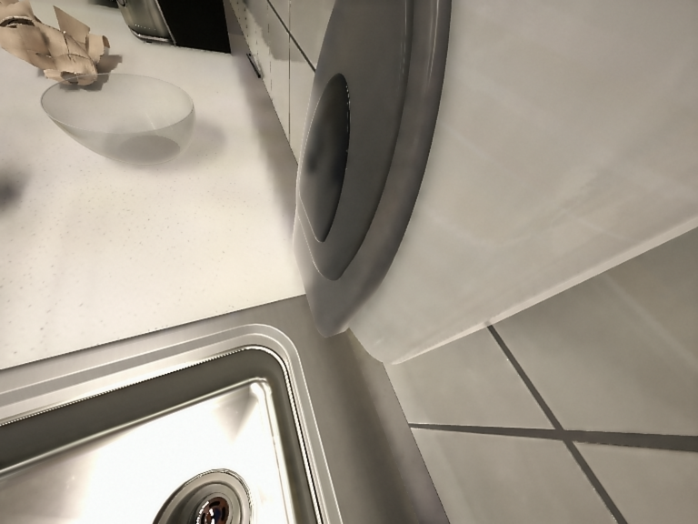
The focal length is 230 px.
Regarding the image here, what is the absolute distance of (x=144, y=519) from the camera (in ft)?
0.937

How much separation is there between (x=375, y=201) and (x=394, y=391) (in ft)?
1.029

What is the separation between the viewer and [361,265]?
2.99 inches

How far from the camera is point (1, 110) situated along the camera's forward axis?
42.7cm

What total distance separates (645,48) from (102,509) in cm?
53.6

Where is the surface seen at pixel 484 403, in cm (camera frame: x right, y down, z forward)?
(10.2, 10.7, 17.3)

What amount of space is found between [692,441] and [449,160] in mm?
147

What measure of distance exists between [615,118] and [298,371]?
32.6 cm

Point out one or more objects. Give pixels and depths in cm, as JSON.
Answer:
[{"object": "crumpled beige wad", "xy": [75, 35], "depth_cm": 54.7}, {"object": "black coffee maker", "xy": [185, 25], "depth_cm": 68.8}, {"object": "clear plastic bowl", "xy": [124, 114], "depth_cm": 45.2}, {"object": "wall-mounted dispenser", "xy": [355, 110], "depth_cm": 5.8}]

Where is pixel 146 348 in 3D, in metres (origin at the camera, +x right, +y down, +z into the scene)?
(-0.238, 0.102, 0.271)

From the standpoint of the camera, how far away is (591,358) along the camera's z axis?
0.110 m

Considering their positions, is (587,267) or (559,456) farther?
(559,456)

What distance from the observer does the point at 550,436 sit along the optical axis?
0.135 m

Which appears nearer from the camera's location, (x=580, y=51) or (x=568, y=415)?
(x=580, y=51)

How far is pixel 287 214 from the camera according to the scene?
1.451ft

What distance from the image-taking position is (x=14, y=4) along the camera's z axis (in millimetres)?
482

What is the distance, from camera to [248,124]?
57.8cm

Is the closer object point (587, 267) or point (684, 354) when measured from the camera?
point (587, 267)
